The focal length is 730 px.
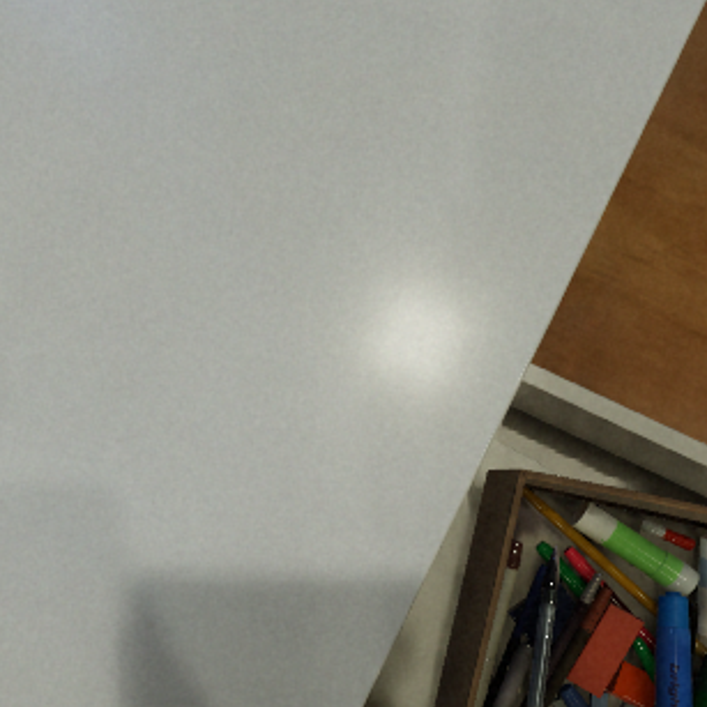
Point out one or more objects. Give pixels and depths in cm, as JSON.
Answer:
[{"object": "blue cylinder", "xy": [675, 682], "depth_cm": 38.2}, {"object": "green glue stick", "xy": [629, 549], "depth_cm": 41.1}]

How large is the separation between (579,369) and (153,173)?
799 millimetres

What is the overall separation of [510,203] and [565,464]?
41.3 centimetres

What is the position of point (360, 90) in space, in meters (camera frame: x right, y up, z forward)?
(0.002, 0.066, 0.194)

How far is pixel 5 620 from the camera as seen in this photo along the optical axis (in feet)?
0.577

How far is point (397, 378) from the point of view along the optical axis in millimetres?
182

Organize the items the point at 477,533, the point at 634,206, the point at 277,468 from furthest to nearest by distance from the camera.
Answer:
the point at 634,206, the point at 477,533, the point at 277,468

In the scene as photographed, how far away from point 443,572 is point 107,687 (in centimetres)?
36.7

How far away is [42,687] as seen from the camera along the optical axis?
0.567 ft

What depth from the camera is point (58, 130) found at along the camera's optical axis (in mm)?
195

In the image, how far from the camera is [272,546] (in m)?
0.177

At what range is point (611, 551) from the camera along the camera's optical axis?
0.419 metres

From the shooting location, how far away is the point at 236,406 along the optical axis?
0.183 meters

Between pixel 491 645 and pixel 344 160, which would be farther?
pixel 491 645

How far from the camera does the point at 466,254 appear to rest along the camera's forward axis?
0.613 ft

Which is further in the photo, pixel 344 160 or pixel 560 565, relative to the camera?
pixel 560 565

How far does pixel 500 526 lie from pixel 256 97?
0.842ft

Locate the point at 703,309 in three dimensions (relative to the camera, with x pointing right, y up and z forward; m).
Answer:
(0.442, 0.053, 0.922)
